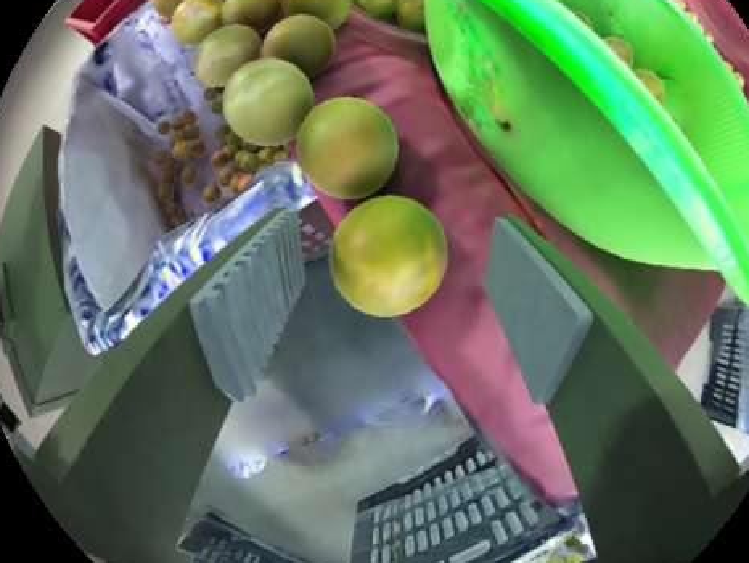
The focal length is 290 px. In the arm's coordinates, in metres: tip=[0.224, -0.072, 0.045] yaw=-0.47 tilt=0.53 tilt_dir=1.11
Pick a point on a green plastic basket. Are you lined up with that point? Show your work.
Green plastic basket: at (507, 66)
Spot straight below the gripper: (393, 256)
Error right in the image ~ 0.030 m
Error up in the image ~ 0.049 m
Image right, in the arm's axes = (cos(yaw), sin(yaw)) = (cos(-0.47), sin(-0.47)) = (0.892, -0.453)
Image up, in the arm's axes = (-sin(yaw), cos(yaw)) = (0.453, 0.892)
Move = error right * image right + error up * image up = 0.030 * (0.892, -0.453) + 0.049 * (0.453, 0.892) = (0.049, 0.030) m
Goal = tip + move = (0.224, -0.072) + (0.049, 0.030) = (0.273, -0.042) m
Distance to move = sqrt(0.049**2 + 0.030**2) = 0.057 m
Lined up (within 0.02 m)? 0.057 >= 0.02, so no
